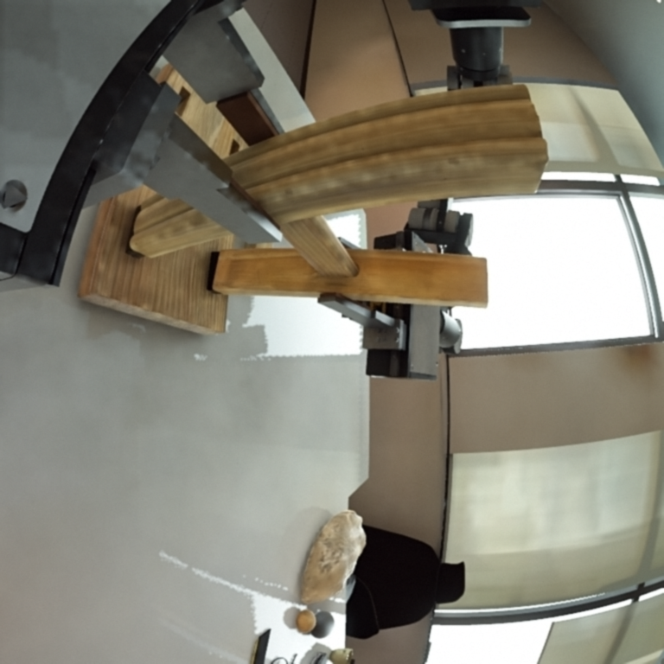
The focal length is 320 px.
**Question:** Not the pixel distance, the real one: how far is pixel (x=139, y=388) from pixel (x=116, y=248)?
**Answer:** 103 mm

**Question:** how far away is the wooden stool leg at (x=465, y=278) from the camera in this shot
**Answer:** 210 mm

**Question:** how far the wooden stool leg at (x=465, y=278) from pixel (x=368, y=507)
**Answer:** 1685 mm

